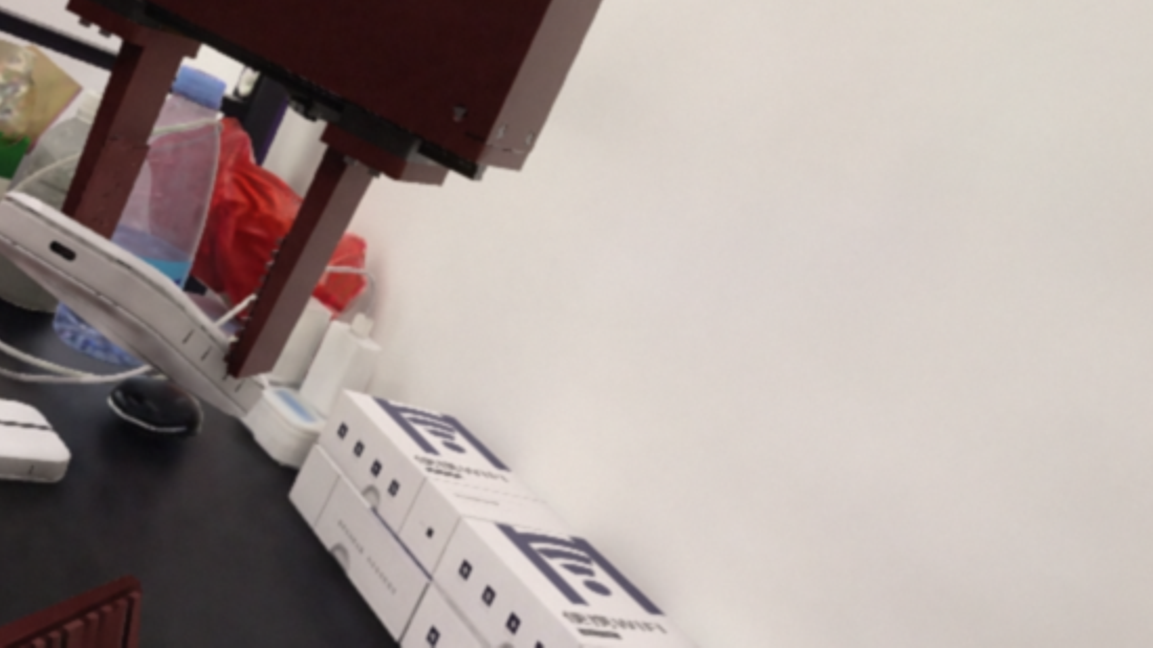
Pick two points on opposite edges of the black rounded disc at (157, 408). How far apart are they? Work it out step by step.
Actual size: about 5.5 cm
Endpoints: (115, 388), (200, 430)
Size in the image = sqrt((200 - 115)^2 + (430 - 388)^2) = 95 px
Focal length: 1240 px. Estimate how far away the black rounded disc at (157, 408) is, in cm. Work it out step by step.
Distance = focal length * actual size / size in the image = 1240 * 5.5 / 95 = 71.8 cm
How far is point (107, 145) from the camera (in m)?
0.38
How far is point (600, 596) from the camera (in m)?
0.59
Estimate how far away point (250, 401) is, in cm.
39.7
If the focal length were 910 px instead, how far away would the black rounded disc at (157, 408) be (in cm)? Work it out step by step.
Distance = focal length * actual size / size in the image = 910 * 5.5 / 95 = 52.7 cm
